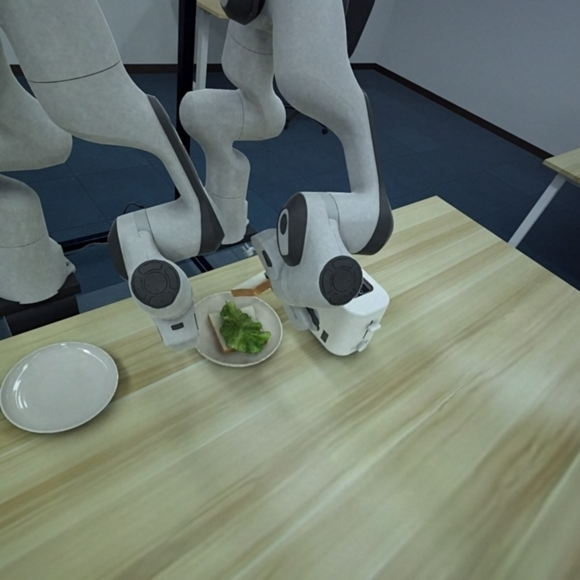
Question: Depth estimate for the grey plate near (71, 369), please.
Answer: 798 mm

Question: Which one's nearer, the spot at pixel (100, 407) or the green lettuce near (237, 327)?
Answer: The spot at pixel (100, 407)

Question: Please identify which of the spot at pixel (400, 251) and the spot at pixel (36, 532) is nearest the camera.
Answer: The spot at pixel (36, 532)

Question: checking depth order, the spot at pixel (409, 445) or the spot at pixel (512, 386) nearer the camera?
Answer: The spot at pixel (409, 445)

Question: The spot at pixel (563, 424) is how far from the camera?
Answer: 967 mm

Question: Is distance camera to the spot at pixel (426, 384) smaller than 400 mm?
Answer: No

